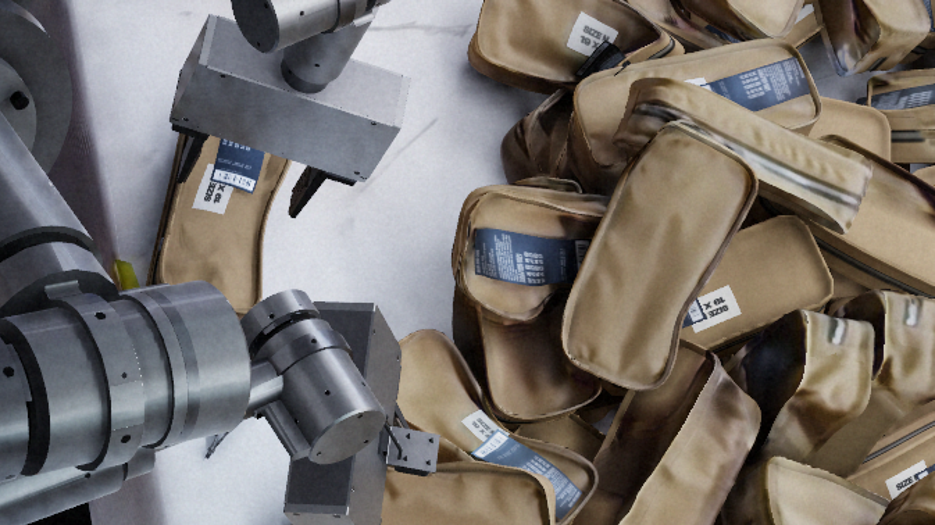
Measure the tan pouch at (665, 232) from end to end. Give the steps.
Physical size ~ 19.5 cm
Opposite edges: (596, 376), (711, 137)
Size in the image = sqrt((711 - 596)**2 + (376 - 137)**2) = 265 px
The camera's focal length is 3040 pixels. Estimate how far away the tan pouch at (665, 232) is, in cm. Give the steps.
Depth = focal length * physical size / size in the image = 3040 * 19.5 / 265 = 223.7 cm
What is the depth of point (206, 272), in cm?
223.9
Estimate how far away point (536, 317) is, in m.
2.272
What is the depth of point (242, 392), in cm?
142.3
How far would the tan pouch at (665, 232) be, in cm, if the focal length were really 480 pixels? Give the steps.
Depth = focal length * physical size / size in the image = 480 * 19.5 / 265 = 35.3 cm
